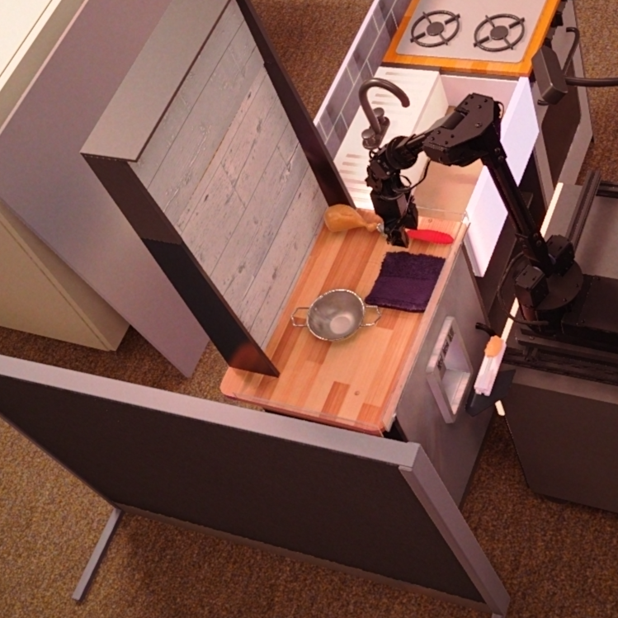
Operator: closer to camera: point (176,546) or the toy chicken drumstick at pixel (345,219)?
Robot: the toy chicken drumstick at pixel (345,219)
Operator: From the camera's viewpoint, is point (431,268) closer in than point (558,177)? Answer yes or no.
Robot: yes
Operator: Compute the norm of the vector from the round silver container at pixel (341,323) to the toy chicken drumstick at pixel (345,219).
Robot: 0.19 m
